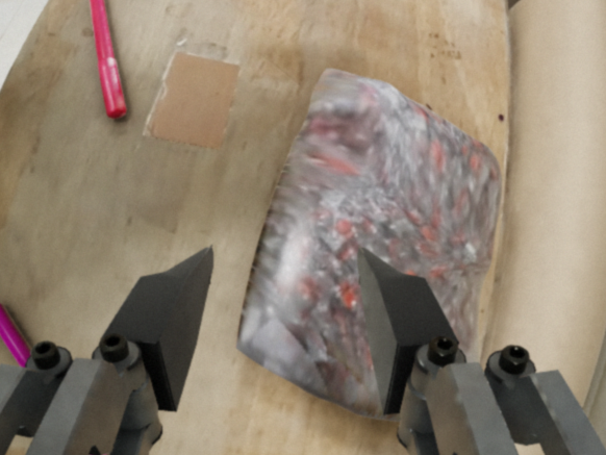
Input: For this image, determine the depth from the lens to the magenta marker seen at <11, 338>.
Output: The magenta marker seen at <11, 338> is at a depth of 23.9 centimetres.
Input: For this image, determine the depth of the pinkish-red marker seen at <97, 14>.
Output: The pinkish-red marker seen at <97, 14> is at a depth of 28.4 centimetres.
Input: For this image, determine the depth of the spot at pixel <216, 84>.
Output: The spot at pixel <216, 84> is at a depth of 30.8 centimetres.
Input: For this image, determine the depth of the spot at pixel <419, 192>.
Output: The spot at pixel <419, 192> is at a depth of 27.1 centimetres.
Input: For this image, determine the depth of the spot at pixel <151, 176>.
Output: The spot at pixel <151, 176> is at a depth of 28.9 centimetres.
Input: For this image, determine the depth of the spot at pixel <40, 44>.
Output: The spot at pixel <40, 44> is at a depth of 28.6 centimetres.
